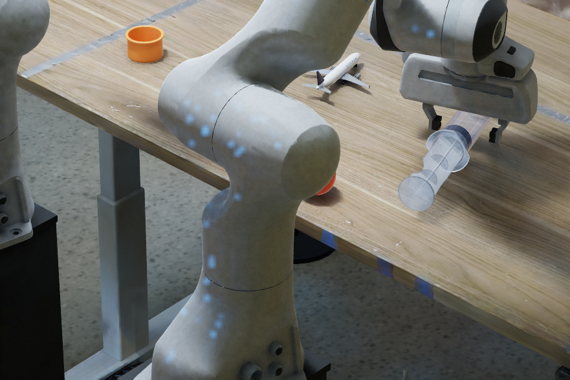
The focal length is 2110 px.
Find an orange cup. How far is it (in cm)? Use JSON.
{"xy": [148, 44], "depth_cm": 328.5}
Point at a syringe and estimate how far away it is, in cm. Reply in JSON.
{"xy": [423, 184], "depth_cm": 289.1}
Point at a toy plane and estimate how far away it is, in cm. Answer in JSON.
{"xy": [330, 77], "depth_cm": 322.2}
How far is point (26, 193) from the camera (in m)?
2.868
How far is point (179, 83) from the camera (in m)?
2.473
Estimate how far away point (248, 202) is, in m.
2.429
